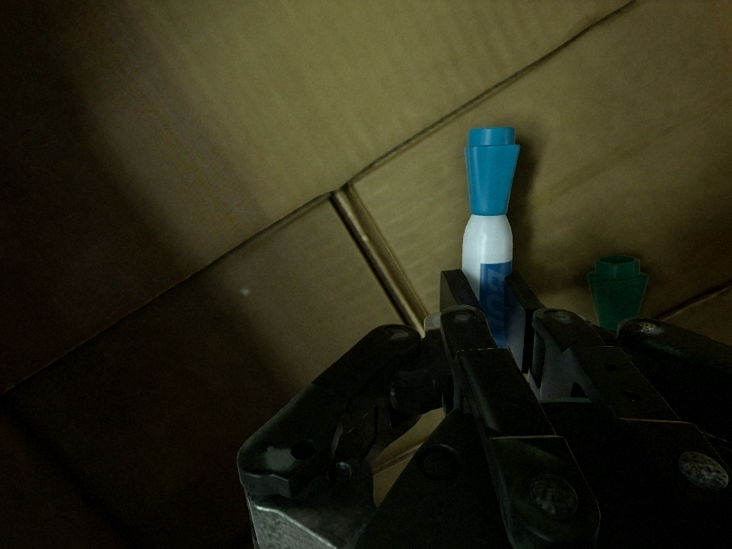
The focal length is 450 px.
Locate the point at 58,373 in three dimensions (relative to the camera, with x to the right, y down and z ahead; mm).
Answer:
(-131, 42, 193)

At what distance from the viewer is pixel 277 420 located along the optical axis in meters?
0.093

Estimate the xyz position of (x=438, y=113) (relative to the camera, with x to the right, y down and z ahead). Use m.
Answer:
(0.027, -0.059, 0.166)

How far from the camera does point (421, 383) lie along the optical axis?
0.383 feet

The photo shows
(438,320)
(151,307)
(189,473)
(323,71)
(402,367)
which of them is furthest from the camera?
(189,473)

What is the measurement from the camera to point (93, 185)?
17.0cm

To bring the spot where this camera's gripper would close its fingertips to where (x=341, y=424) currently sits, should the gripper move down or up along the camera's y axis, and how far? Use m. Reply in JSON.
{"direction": "down", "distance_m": 0.025}

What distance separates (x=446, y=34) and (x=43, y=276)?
0.178 metres

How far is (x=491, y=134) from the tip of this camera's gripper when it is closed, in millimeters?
57

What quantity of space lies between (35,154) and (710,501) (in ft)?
0.704

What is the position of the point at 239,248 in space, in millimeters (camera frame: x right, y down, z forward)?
(-51, -10, 180)

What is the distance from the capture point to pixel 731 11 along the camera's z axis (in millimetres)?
162

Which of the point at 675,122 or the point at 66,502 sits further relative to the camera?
the point at 66,502

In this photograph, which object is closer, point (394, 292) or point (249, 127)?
point (249, 127)

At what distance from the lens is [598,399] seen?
90 millimetres

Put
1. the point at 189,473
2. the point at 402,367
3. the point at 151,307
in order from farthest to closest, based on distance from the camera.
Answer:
the point at 189,473
the point at 151,307
the point at 402,367

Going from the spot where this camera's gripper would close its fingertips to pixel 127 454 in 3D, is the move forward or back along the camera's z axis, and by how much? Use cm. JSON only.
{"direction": "forward", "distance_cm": 3.4}

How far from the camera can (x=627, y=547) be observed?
0.066m

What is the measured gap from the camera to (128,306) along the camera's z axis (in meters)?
0.182

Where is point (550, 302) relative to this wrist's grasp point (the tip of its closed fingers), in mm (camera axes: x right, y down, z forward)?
(34, 5, 21)

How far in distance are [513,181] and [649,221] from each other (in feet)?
0.191

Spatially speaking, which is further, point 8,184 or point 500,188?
point 8,184

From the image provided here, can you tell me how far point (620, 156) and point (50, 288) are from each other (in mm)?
230

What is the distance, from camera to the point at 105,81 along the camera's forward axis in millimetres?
162

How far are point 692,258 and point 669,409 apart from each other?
0.429 feet

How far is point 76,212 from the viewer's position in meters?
0.173

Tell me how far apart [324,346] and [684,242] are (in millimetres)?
154
